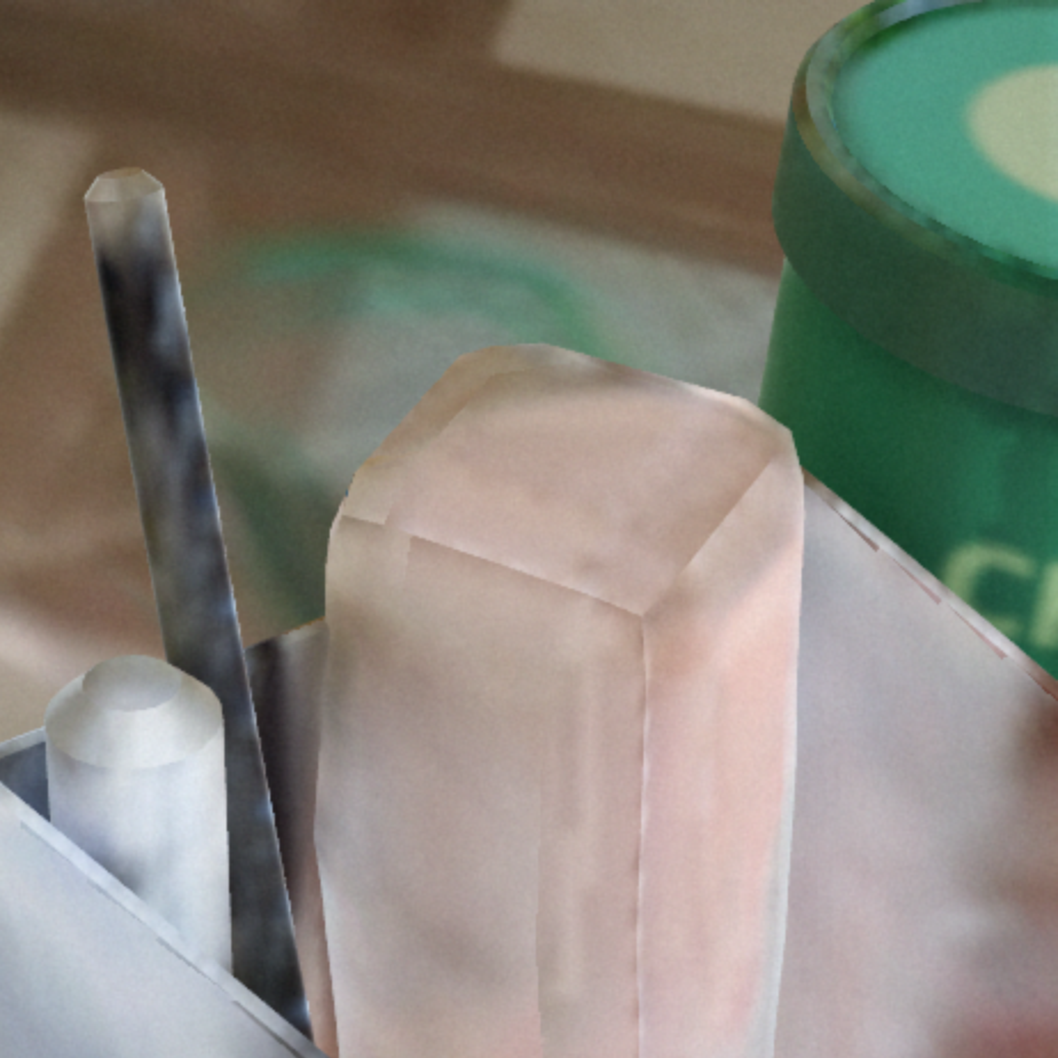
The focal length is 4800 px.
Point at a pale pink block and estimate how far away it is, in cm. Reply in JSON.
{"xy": [651, 640], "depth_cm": 44.7}
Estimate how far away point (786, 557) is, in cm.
47.0
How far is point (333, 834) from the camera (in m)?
0.48
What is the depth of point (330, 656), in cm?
46.9
